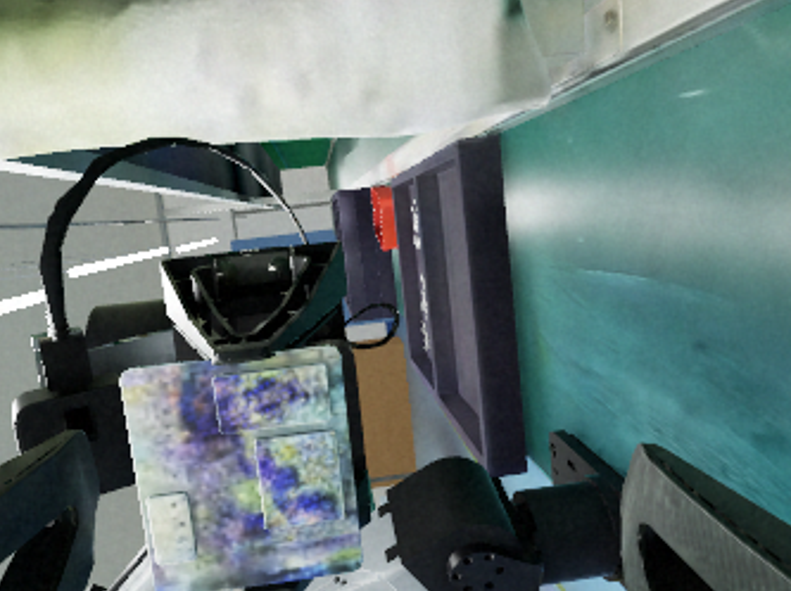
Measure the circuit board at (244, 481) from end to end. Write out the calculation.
Physical size ≈ 6.4 cm
Endpoints: (230, 366), (258, 586)
Size in pixels = √((258 - 230)² + (586 - 366)²) = 222 px
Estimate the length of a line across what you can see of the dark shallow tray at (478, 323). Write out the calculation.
Physical size ≈ 34.9 cm
Endpoints: (444, 147), (469, 450)
Size in pixels = √((469 - 444)² + (450 - 147)²) = 304 px
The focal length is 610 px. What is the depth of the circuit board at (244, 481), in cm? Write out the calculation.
Depth = focal length × physical size / size in pixels = 610 × 6.4 / 222 = 17.6 cm
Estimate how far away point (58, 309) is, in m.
0.23
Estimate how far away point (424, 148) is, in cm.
96.4
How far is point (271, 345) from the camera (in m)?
0.16
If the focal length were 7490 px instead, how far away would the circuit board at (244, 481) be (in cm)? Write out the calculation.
Depth = focal length × physical size / size in pixels = 7490 × 6.4 / 222 = 215.9 cm
